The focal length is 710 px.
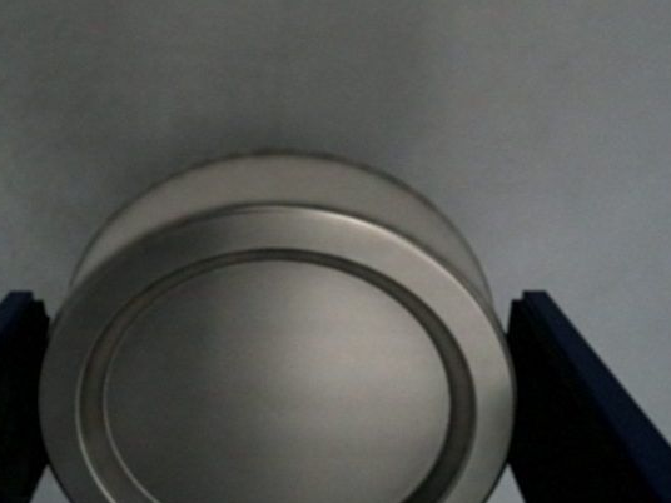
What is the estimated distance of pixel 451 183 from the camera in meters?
0.169

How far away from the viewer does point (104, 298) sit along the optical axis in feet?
0.305

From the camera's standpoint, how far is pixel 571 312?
0.185m

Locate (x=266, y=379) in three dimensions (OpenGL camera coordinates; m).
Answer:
(-0.010, -0.019, -0.104)

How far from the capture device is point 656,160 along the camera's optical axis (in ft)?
0.556

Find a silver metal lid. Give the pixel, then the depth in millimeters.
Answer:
[264, 404], 106 millimeters

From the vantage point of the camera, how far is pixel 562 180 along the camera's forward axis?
17.0 centimetres

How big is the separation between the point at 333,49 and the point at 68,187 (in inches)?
2.70

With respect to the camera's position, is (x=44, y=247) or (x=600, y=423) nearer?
(x=600, y=423)

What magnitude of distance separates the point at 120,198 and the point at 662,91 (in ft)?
0.408

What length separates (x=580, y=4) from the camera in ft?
0.505

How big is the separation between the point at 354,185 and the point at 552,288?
99mm

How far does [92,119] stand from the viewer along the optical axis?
0.514ft

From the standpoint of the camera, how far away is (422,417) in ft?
0.354

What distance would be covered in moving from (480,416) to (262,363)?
0.032 meters

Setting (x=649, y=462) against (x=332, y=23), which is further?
(x=332, y=23)

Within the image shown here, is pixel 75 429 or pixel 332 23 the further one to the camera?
pixel 332 23

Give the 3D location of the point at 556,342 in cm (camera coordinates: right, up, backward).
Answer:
(3.1, -1.3, -10.2)
